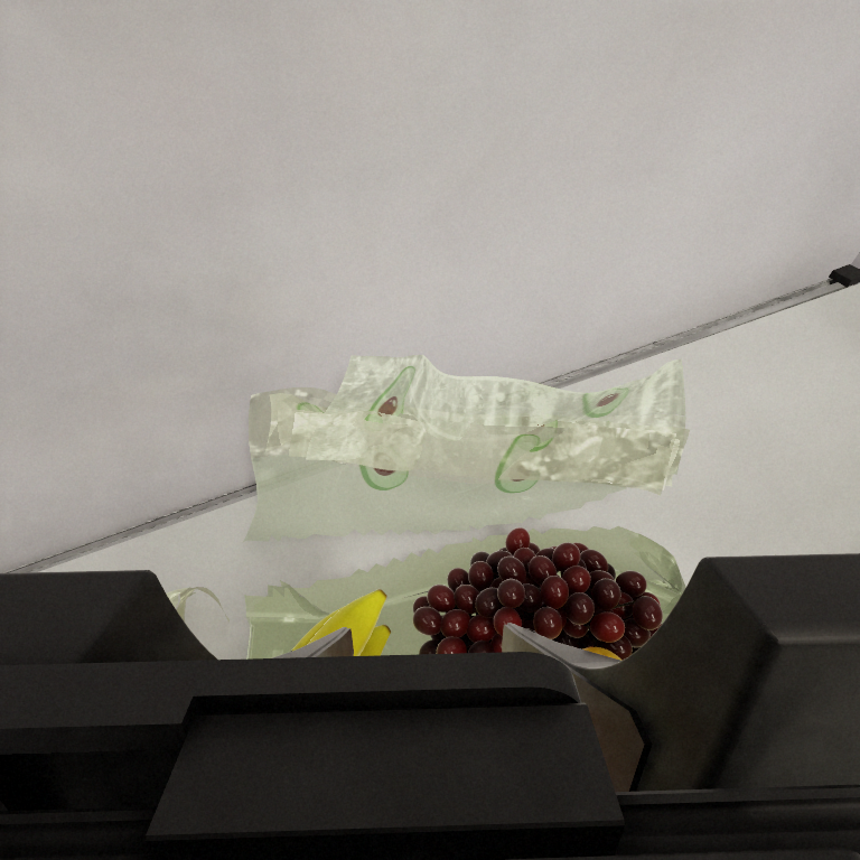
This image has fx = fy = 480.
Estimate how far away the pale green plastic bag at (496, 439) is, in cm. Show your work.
Physical span ~ 34.2 cm
Opposite edges: (249, 451), (689, 430)
Apparent span = sqrt((689 - 249)**2 + (451 - 430)**2) = 441 px
Distance from the camera = focal length * physical span / apparent span = 480 * 34.2 / 441 = 37.2 cm
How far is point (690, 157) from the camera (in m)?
0.420
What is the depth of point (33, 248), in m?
0.268
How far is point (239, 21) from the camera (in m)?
0.238
